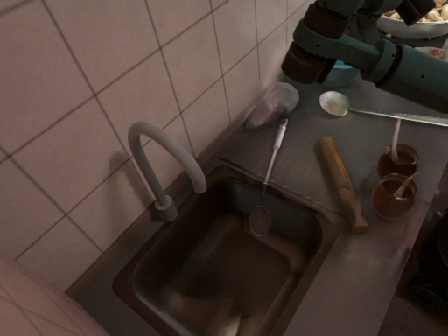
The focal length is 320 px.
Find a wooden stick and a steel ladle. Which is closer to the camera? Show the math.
Wooden stick: at (354, 218), depth ≈ 66.2 cm
Steel ladle: at (342, 105), depth ≈ 94.0 cm
Compare the depths: 66.2 < 94.0
Answer: wooden stick
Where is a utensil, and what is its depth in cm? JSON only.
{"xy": [260, 220], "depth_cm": 78.2}
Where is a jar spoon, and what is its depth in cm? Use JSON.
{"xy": [394, 147], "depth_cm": 72.2}
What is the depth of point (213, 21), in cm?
68.5
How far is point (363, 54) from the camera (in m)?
0.441
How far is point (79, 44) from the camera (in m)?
0.473
